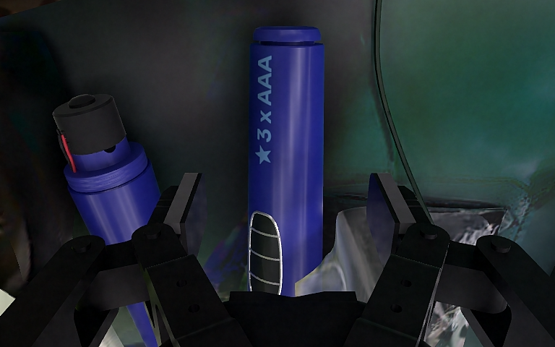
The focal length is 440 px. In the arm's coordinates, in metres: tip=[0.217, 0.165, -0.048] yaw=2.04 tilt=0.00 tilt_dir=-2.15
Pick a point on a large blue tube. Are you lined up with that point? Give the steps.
Large blue tube: at (276, 246)
Going straight down, the gripper lands at: (286, 169)
Gap right in the image ≈ -0.004 m
Gap up in the image ≈ -0.037 m
Image right, in the arm's axes = (cos(yaw), sin(yaw)) = (cos(2.04), sin(2.04)) = (-0.452, 0.892)
Image up, in the arm's axes = (-sin(yaw), cos(yaw)) = (-0.892, -0.452)
Move = gap right × image right + gap up × image up = -0.004 × (-0.452, 0.892) + (-0.037) × (-0.892, -0.452) = (0.035, 0.013) m
Target = tip + move = (0.217, 0.165) + (0.035, 0.013) = (0.252, 0.178) m
Length of the move = √(0.035² + 0.013²) = 0.037 m
Lined up (within 0.02 m)? 0.037 ≥ 0.02, so no
